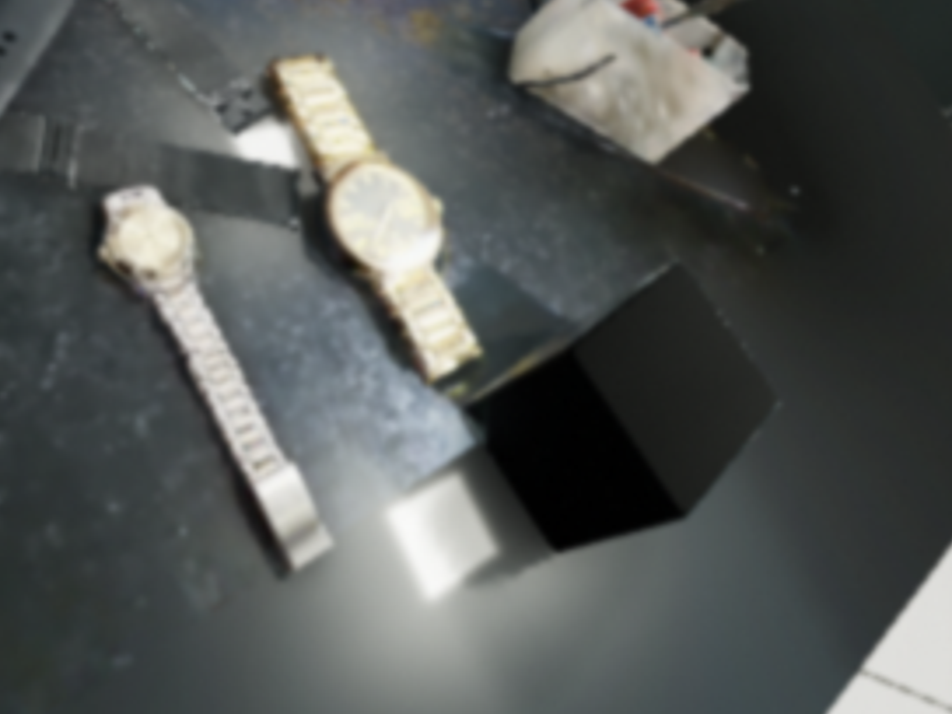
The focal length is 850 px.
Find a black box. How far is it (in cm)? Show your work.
Pixel: (673, 369)
Opposite edges: (515, 496), (741, 345)
Size in pixels = sqrt((741 - 515)^2 + (496 - 345)^2) = 272 px
Physical size: about 9.5 cm
Depth = focal length * physical size / size in pixels = 850 * 9.5 / 272 = 29.7 cm
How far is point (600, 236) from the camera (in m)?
0.387
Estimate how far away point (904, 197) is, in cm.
56.1
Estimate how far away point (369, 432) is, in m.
0.283
